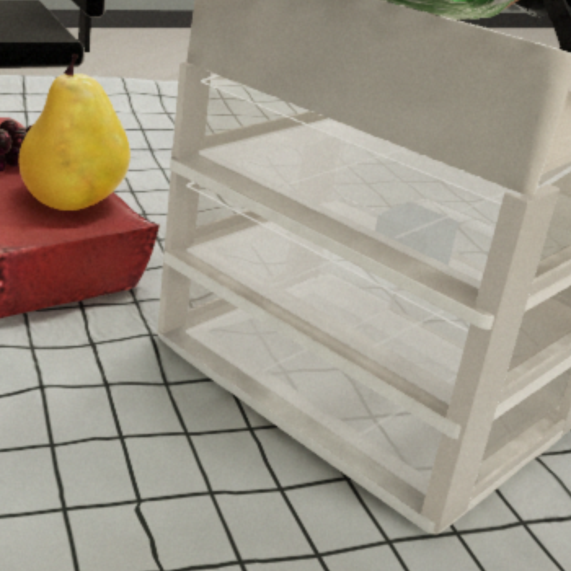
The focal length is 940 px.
will need to grip the yellow pear at (x=57, y=147), how wide is it
(in centimetres) Tell me briefly.
Answer: About 7.0 cm.
Guess how far the yellow pear at (x=57, y=147) is from the lens. (in centimetres) Tell me briefly.
Answer: Looks like 63.0 cm.
